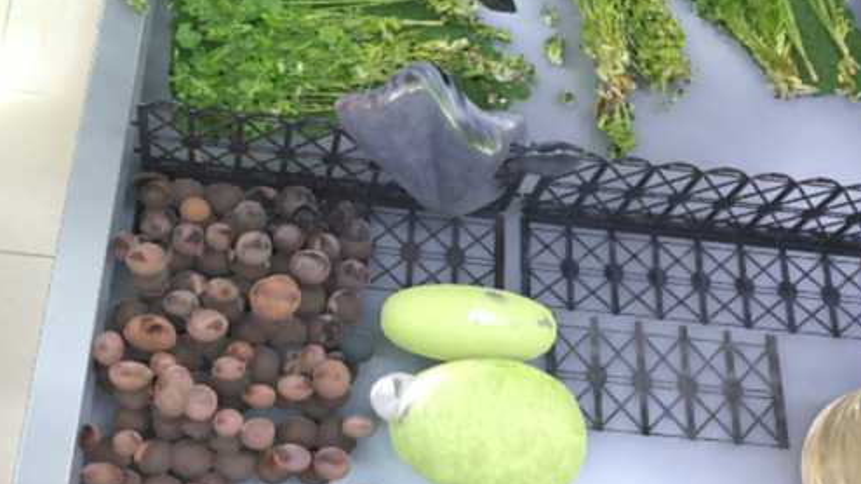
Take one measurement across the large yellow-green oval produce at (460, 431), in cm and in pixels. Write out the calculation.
True size ≈ 15.7 cm
Edges: (390, 431), (585, 431)
Size in the image = 585 - 390 = 195 px
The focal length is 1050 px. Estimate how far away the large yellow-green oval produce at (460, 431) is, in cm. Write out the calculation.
Depth = focal length × true size / size in the image = 1050 × 15.7 / 195 = 84.5 cm
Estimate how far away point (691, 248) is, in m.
1.038
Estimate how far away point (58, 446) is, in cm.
84.5
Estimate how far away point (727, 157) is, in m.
1.089
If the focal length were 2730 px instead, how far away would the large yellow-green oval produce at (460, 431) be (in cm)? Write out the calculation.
Depth = focal length × true size / size in the image = 2730 × 15.7 / 195 = 219.8 cm
